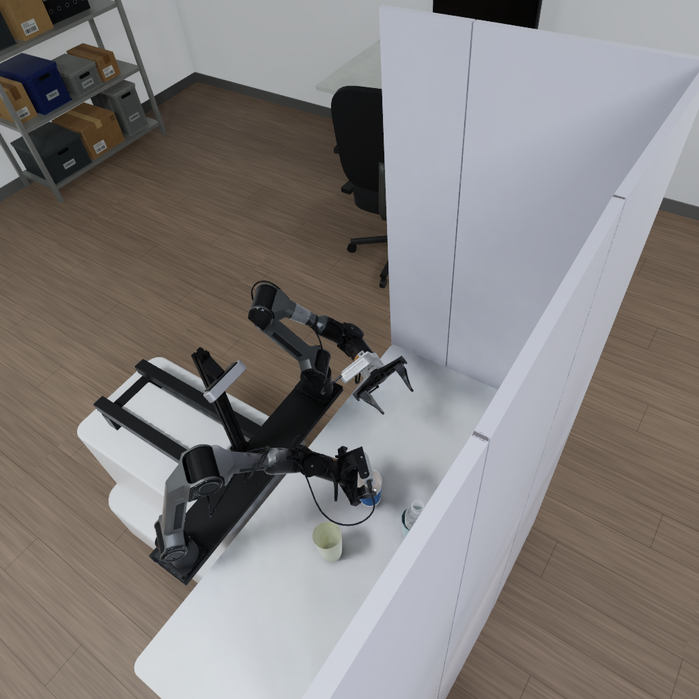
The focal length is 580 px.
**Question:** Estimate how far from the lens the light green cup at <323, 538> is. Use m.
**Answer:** 1.51

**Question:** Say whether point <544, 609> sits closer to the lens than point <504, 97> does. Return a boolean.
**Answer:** False

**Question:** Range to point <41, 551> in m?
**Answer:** 2.38

